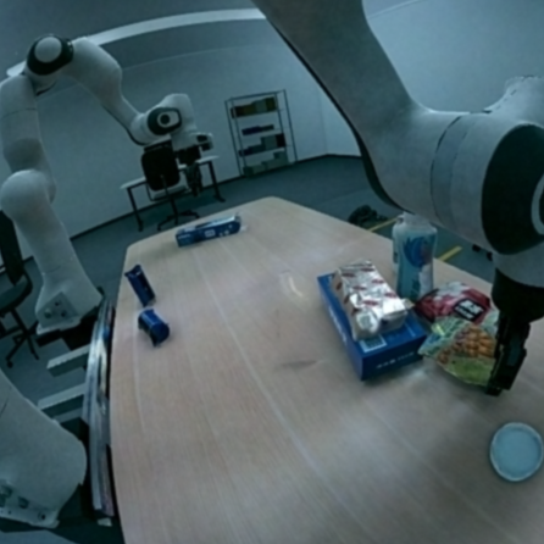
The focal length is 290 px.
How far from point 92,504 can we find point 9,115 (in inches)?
29.26

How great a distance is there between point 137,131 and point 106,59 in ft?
0.82

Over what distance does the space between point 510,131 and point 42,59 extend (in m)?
0.79

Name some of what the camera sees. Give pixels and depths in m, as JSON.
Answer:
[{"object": "dark blue snack pack", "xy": [156, 334], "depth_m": 0.506}, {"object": "light blue bottle", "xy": [411, 262], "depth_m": 0.407}, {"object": "blue box", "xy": [379, 348], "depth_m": 0.333}, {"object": "green snack bag", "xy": [453, 351], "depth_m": 0.299}, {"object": "round lid", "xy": [510, 442], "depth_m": 0.200}, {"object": "silver foil snack pack", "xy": [377, 304], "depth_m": 0.359}]

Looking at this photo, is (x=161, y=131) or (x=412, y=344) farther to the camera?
(x=161, y=131)

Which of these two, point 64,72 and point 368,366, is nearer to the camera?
point 368,366

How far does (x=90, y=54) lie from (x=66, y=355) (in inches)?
28.36

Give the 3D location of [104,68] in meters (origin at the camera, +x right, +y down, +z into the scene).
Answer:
(-0.442, -0.500, 0.515)

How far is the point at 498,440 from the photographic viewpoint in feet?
0.69

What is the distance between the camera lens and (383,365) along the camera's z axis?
33.9 centimetres

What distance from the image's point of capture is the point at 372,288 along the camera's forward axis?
1.275 feet

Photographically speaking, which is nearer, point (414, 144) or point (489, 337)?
point (414, 144)

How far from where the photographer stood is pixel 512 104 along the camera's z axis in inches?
4.65

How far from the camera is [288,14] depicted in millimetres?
119

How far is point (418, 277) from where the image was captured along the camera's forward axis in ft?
1.35

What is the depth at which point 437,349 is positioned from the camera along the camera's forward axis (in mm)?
309

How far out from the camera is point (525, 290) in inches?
7.62

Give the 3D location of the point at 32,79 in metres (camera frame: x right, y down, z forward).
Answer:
(-0.592, -0.438, 0.408)
